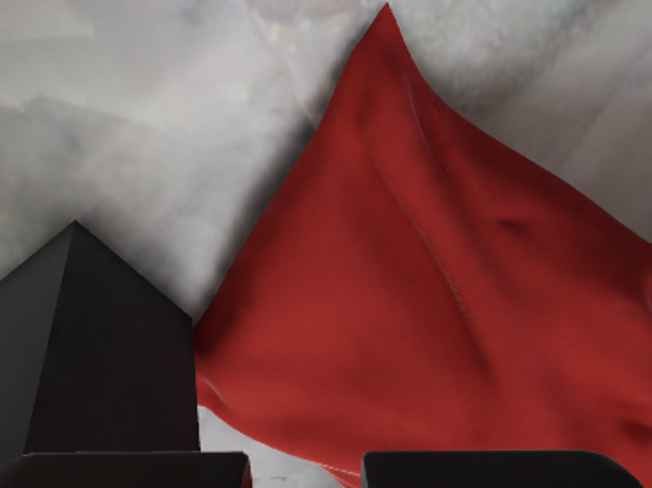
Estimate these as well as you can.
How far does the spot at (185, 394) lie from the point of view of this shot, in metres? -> 0.506 m
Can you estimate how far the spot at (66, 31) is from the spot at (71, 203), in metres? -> 0.137 m
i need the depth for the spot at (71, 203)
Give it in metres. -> 0.525 m
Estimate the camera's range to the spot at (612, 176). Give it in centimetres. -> 62.7 cm
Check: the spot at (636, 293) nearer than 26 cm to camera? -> no
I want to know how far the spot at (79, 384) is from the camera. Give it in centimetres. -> 40.1 cm
